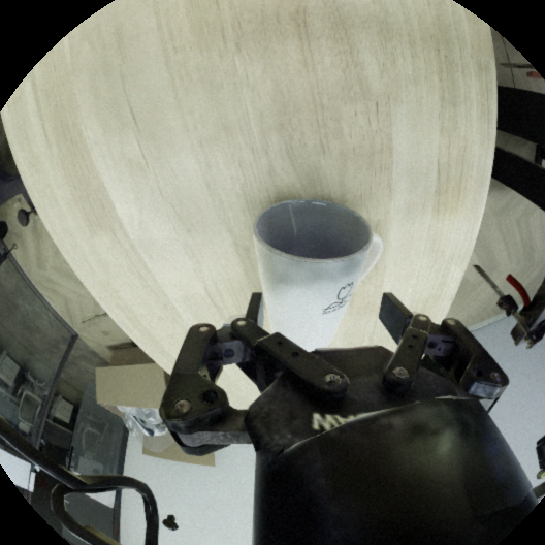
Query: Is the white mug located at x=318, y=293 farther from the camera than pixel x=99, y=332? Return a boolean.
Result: false
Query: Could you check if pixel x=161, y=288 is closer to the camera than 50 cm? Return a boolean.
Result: true
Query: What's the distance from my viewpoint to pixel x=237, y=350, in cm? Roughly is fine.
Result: About 11 cm.
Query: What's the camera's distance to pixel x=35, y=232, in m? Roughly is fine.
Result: Pixel x=35, y=232 sits about 0.84 m away.
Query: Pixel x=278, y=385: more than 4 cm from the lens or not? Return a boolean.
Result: true
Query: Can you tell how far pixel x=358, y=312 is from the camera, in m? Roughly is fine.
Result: Looks like 0.28 m.
